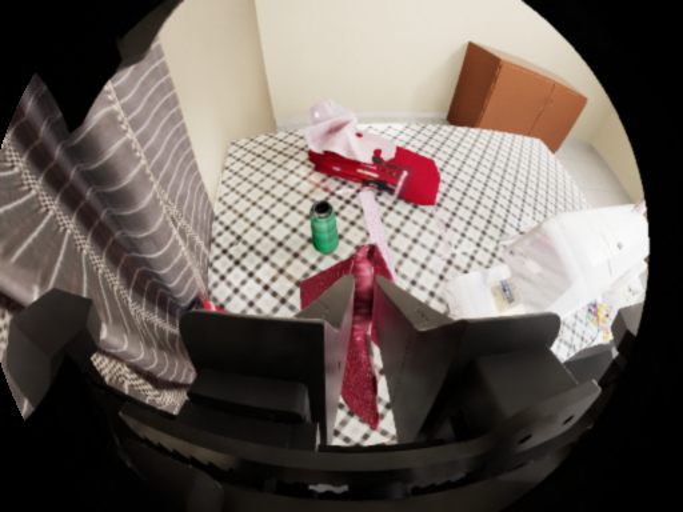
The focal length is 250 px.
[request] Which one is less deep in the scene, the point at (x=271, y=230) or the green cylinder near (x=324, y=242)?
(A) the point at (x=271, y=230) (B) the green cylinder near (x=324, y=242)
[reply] B
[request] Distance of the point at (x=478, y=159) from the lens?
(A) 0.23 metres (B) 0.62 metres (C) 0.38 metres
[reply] B
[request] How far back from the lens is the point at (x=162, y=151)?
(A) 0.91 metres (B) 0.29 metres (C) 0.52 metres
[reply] B
